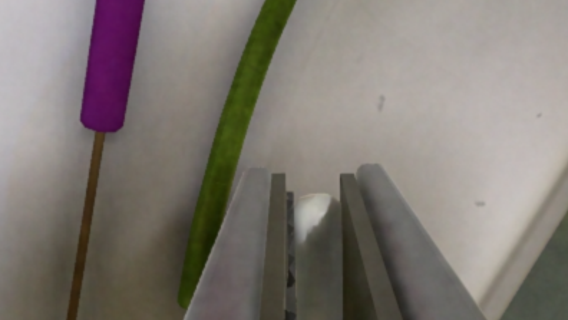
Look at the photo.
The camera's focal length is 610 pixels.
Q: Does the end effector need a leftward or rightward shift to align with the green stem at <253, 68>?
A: Left
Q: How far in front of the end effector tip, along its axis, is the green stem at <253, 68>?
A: ~6.6 centimetres
